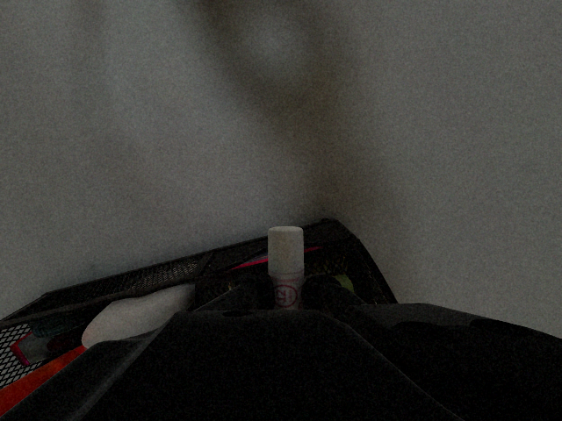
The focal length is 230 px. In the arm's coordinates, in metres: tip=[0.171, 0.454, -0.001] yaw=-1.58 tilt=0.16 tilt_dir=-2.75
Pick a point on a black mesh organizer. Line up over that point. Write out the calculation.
Black mesh organizer: at (201, 274)
Spot straight below the gripper: (294, 268)
Gap right in the image ~ -0.052 m
Gap up in the image ~ -0.005 m
Image right, in the arm's axes = (cos(yaw), sin(yaw)) = (cos(-1.58), sin(-1.58)) = (-0.009, -1.000)
Image up, in the arm's axes = (-sin(yaw), cos(yaw)) = (1.000, -0.009)
Move = gap right * image right + gap up * image up = -0.052 * (-0.009, -1.000) + (-0.005) * (1.000, -0.009) = (-0.005, 0.052) m
New position = tip + move = (0.171, 0.454) + (-0.005, 0.052) = (0.166, 0.506) m
Distance to move = sqrt((-0.005)**2 + 0.052**2) = 0.052 m
Lined up to begin with (within 0.02 m)? 0.052 >= 0.02, so no
